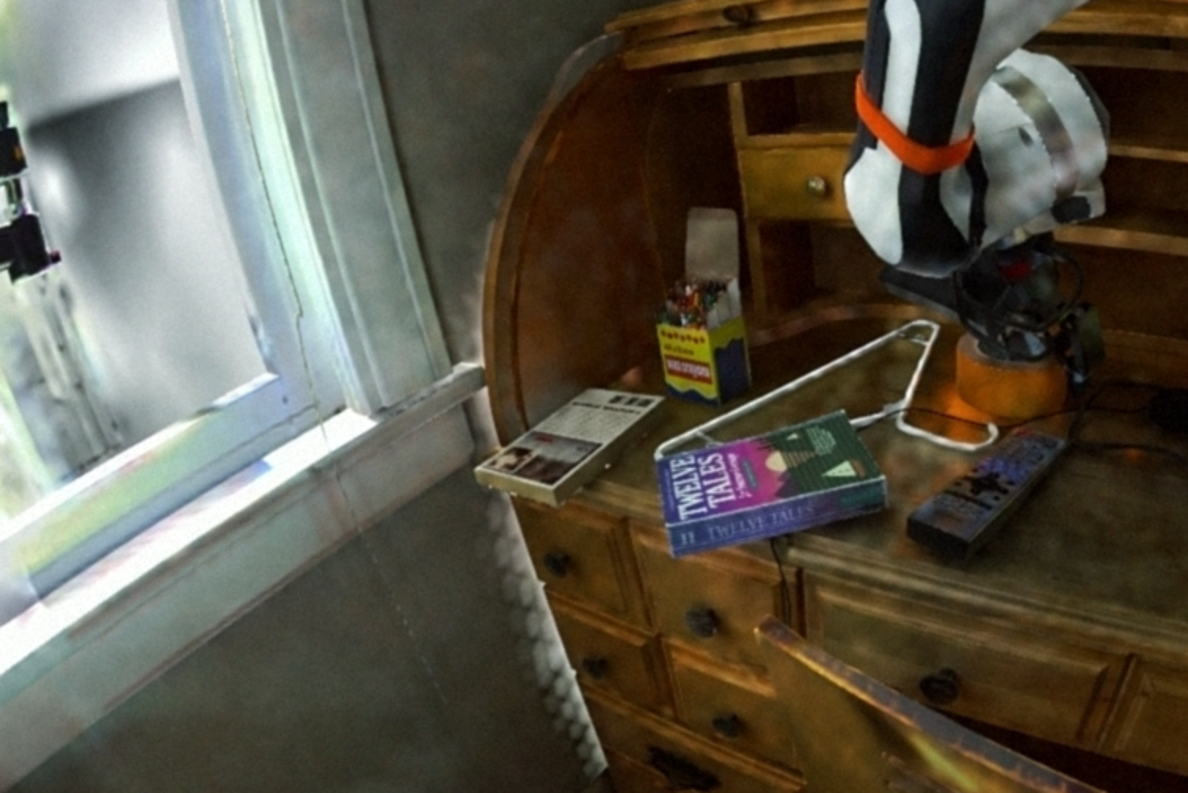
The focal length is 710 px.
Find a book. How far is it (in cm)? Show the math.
Position in the image: (841, 486)
Opposite edges: (662, 509), (872, 457)
Apparent size = √((872 - 662)² + (509 - 457)²) = 216 px
True size ≈ 16.7 cm
Distance from the camera = focal length · true size / apparent size = 710 · 16.7 / 216 = 54.9 cm
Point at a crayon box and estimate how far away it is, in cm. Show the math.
Position in the image: (722, 346)
Opposite edges: (691, 207), (708, 404)
Apparent size = √((708 - 691)² + (404 - 207)²) = 198 px
True size ≈ 21.2 cm
Distance from the camera = focal length · true size / apparent size = 710 · 21.2 / 198 = 76.0 cm
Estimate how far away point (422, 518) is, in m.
0.726
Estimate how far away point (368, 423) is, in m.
0.632
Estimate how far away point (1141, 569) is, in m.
0.415
